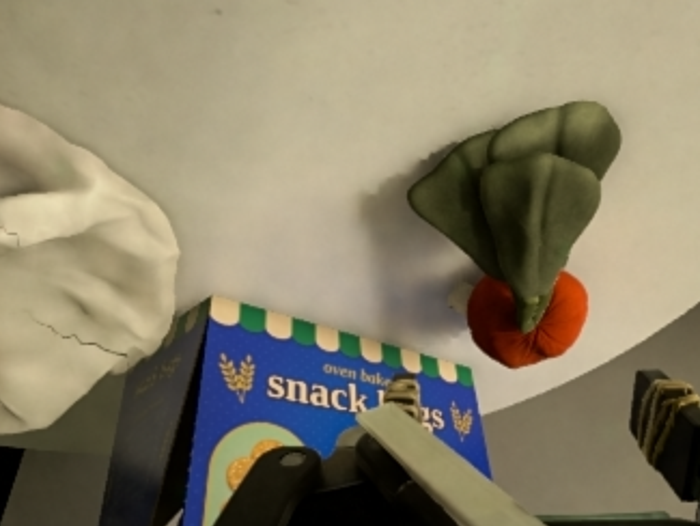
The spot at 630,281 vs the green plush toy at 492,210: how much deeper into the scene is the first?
10 cm
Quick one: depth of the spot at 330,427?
37 cm
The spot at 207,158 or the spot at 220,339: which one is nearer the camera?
the spot at 207,158
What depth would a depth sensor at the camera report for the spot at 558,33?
24 cm
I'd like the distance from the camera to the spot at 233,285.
39 cm
